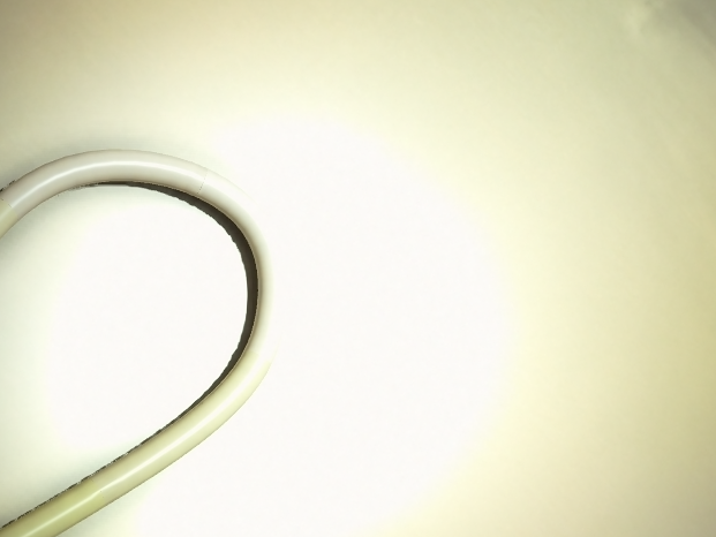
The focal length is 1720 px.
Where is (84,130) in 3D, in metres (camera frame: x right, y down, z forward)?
(-0.053, -0.027, 0.334)

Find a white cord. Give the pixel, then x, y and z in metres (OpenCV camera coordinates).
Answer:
(255, 357), at (-0.020, 0.017, 0.334)

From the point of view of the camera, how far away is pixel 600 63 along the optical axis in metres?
0.39

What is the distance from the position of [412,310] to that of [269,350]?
3.7 cm

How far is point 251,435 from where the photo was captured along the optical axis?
1.108ft

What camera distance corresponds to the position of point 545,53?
0.38 meters

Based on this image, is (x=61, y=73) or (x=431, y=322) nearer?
(x=61, y=73)

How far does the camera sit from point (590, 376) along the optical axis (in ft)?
1.22

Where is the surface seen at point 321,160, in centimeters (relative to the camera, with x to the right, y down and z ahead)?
(-0.8, -2.2, 35.4)

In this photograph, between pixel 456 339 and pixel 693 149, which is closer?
pixel 456 339

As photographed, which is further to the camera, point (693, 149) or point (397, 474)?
point (693, 149)

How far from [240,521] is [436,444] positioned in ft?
0.15

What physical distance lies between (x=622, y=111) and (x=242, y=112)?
9.2 centimetres

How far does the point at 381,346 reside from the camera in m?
0.35

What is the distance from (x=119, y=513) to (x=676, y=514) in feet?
0.41

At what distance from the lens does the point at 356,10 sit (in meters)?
0.36

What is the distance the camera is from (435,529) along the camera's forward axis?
1.151 ft

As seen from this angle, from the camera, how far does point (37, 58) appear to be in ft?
1.09
